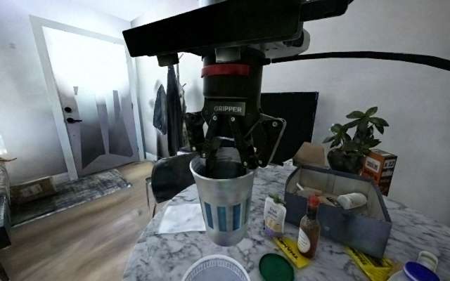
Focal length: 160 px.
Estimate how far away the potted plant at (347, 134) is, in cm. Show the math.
Real span ≈ 25.0 cm
Opposite edges: (332, 124), (369, 148)
Apparent span = √((369 − 332)² + (148 − 124)²) = 44 px
Distance = focal length × real span / apparent span = 160 × 25.0 / 44 = 90.9 cm
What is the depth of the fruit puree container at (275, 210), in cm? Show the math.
Real span ≈ 10.3 cm
Opposite edges: (272, 235), (275, 203)
Apparent span = √((275 − 272)² + (235 − 203)²) = 32 px
Distance = focal length × real span / apparent span = 160 × 10.3 / 32 = 51.5 cm
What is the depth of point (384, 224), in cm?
42.0
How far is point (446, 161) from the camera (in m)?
0.96
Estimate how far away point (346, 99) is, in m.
1.19
